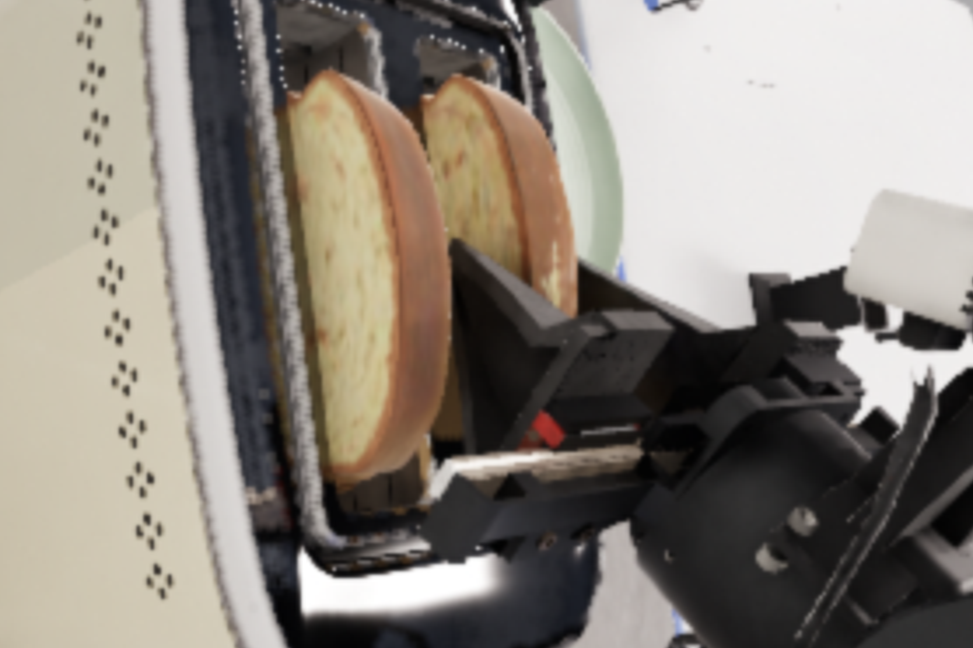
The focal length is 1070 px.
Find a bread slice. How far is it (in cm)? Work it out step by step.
Position in the image: (393, 313)
Endpoints: (356, 81), (402, 465)
Size in pixels = √((402 - 356)² + (465 - 81)²) = 387 px
Real size ≈ 9.3 cm
Depth = focal length × real size / size in pixels = 1070 × 9.3 / 387 = 25.7 cm
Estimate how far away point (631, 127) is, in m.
0.715
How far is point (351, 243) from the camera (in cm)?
26.1
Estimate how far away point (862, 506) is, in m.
0.216
